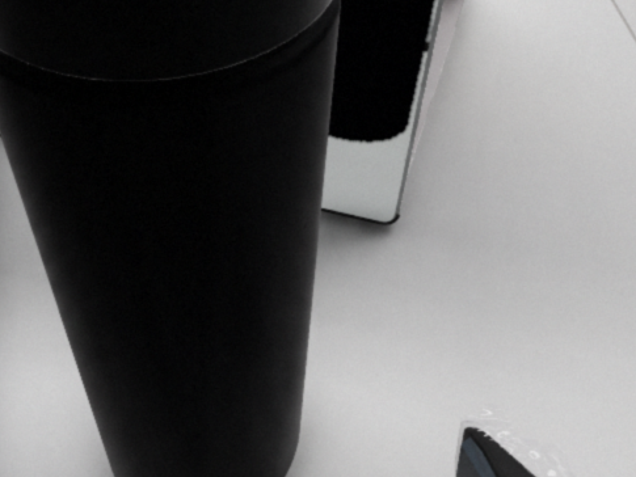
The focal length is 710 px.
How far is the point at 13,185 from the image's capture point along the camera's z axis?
30.8 centimetres

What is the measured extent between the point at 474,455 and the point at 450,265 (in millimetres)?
191

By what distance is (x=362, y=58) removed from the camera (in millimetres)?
262

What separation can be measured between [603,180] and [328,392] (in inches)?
6.70

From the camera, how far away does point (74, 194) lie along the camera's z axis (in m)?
0.11

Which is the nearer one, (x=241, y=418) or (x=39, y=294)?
(x=241, y=418)

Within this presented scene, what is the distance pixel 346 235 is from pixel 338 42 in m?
0.08

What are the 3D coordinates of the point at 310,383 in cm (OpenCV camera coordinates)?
(-0.3, 5.1, 24.8)

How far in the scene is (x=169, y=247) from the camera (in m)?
0.12

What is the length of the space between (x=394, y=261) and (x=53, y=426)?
0.470 ft

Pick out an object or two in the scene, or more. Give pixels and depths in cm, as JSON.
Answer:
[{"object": "black cylinder", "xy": [158, 264], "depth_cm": 12.2}]

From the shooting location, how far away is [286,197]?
5.03 inches

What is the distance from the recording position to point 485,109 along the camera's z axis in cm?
36.4

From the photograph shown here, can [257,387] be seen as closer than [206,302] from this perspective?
No

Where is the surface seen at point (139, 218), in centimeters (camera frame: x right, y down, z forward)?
(-2.9, -0.3, 11.4)

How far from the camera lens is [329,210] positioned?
305 mm

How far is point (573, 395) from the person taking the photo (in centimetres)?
25.2

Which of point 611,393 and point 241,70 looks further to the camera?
point 611,393
